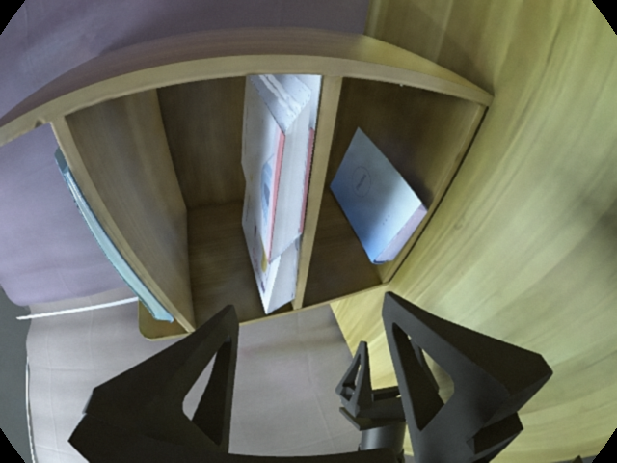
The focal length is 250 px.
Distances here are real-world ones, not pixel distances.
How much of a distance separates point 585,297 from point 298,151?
10.22 inches

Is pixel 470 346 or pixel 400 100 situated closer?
pixel 470 346

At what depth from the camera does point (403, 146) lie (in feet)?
0.941

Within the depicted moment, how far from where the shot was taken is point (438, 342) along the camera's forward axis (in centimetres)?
6.2

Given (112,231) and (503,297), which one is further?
(503,297)

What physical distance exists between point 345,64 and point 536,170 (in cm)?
17.9

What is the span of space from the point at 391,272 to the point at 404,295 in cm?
4.4

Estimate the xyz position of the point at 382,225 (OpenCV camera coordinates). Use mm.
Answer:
(94, -8, 312)

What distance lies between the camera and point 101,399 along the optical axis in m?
0.035

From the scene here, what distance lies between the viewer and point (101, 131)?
123mm

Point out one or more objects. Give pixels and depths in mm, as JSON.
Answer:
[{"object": "blue album", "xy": [368, 202], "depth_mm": 332}]

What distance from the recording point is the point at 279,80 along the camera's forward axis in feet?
0.568

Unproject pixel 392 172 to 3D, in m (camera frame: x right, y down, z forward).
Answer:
(0.101, -0.071, 0.284)

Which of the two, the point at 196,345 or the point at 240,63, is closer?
the point at 196,345

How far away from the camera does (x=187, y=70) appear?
93 mm

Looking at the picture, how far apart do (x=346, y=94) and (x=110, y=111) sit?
35.5 cm

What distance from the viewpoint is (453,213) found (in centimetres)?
25.3

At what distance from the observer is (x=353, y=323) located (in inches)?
23.04
